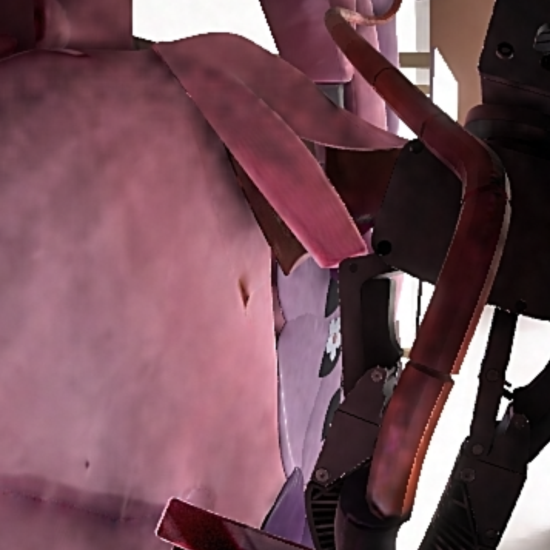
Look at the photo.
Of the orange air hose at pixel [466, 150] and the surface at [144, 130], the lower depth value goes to the orange air hose at pixel [466, 150].
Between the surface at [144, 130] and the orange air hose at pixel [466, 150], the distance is 14.8 centimetres.
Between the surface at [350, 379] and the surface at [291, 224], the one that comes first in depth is the surface at [350, 379].
